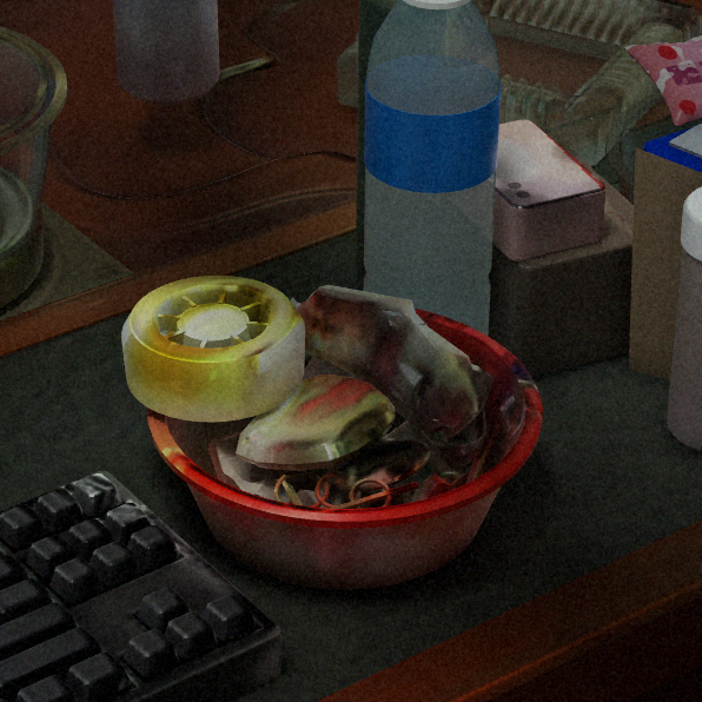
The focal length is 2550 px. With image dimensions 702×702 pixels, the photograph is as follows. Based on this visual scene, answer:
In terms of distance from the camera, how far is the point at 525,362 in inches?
49.43

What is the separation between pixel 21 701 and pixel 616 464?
0.332 metres

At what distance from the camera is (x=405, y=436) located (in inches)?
44.89

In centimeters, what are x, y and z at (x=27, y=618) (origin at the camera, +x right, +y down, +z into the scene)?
(-13.2, 10.9, 104.5)

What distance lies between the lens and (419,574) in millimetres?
1126

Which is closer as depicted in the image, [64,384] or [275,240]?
[64,384]

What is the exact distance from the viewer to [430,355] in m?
1.127

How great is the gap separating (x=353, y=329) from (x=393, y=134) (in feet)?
0.307

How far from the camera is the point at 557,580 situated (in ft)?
3.702

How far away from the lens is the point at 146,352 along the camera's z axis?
1.115 metres

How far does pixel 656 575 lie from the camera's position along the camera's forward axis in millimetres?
1132

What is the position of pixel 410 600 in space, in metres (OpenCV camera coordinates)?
(0.026, 0.109, 1.115)

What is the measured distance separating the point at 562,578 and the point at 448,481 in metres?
0.067

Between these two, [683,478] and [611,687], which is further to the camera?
[683,478]

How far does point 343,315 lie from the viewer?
115.1cm

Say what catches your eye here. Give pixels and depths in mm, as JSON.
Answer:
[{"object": "drink can", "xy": [150, 26], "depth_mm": 1396}, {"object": "plastic water bottle", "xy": [406, 73], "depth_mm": 1153}]

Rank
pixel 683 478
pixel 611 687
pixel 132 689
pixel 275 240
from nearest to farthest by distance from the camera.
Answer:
pixel 132 689
pixel 611 687
pixel 683 478
pixel 275 240

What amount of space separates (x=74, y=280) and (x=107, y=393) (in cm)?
10.9
